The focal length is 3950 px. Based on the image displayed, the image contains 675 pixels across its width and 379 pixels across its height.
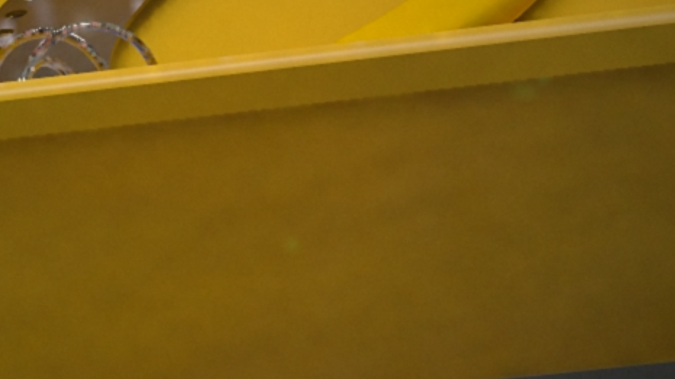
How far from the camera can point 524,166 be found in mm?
495

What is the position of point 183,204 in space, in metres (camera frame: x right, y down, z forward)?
(-0.020, 0.002, 0.501)

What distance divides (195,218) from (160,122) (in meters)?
0.015

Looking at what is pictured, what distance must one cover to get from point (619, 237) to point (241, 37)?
0.505ft

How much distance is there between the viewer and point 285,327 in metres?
0.511

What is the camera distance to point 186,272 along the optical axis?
1.663 ft

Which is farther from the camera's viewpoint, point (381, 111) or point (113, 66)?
point (113, 66)

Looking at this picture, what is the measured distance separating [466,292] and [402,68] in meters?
0.036

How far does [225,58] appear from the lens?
49.0 centimetres

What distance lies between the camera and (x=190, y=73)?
0.488 meters

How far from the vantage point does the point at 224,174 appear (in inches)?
19.62

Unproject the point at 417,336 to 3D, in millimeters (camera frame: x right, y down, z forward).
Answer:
(10, 19, 511)

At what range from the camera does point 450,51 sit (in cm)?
48.4

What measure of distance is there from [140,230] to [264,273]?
0.017 m

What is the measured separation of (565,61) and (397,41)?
21 millimetres

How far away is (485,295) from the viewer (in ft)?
1.662

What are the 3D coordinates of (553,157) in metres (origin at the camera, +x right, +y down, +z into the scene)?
(0.027, -0.004, 0.495)

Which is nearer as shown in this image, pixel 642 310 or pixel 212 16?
pixel 642 310

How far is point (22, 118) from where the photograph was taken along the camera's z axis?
1.613 feet

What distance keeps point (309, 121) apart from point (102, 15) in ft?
0.535

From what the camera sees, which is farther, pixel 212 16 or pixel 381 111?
pixel 212 16
